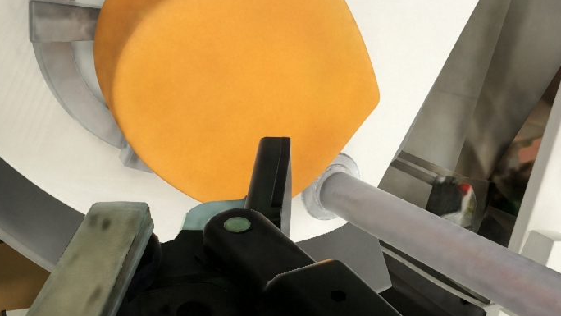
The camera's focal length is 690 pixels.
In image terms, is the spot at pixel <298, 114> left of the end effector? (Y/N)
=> Y
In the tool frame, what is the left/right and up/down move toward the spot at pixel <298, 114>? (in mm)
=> left 37 / down 43
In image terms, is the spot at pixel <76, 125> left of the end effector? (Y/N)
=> Y
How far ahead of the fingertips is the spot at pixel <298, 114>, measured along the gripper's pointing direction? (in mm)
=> 129
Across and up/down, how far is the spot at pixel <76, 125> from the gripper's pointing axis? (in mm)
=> left 141 / down 55
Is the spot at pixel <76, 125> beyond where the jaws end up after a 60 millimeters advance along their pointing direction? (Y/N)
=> Y
